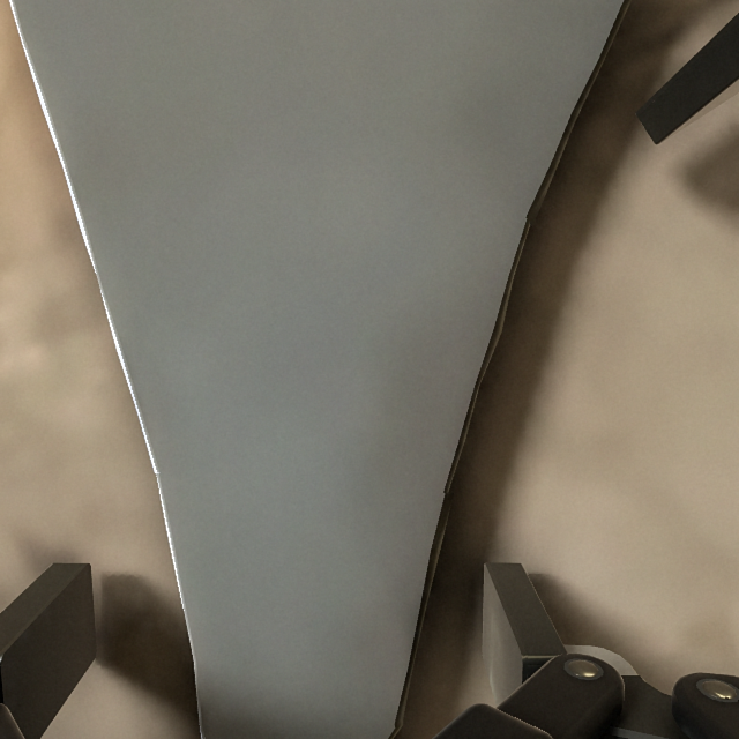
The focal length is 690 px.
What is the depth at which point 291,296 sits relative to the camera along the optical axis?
139mm

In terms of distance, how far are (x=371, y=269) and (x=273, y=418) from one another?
0.04m

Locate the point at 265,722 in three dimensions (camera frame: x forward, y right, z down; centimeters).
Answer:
(13.9, -2.1, 7.1)

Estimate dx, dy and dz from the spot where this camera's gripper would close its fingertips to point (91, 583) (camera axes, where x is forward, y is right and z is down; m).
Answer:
(-0.014, -0.043, -0.005)

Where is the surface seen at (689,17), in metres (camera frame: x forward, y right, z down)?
(0.155, 0.072, -0.080)

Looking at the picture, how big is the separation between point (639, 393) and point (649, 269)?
28 mm

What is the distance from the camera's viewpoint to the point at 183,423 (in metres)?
0.14

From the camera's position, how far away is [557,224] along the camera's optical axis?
156mm

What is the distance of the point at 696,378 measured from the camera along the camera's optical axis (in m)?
0.16

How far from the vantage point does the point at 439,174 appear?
0.14 metres

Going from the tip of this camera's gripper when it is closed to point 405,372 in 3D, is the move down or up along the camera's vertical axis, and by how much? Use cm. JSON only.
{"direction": "up", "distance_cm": 5.1}

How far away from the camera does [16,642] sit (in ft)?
0.39

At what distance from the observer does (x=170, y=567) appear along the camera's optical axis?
15.7 centimetres

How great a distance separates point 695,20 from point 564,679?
14.3 centimetres

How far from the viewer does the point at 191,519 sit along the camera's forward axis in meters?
0.14

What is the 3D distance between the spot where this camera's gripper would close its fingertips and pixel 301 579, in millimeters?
27

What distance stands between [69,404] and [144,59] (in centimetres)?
7.6

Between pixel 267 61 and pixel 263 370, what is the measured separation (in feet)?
0.20

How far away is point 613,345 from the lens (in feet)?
0.51

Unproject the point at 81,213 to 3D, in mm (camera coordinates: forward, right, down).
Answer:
(139, -58, -32)

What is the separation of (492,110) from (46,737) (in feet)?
0.56

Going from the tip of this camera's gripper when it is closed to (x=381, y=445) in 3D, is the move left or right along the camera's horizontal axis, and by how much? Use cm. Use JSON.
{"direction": "right", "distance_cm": 2.0}
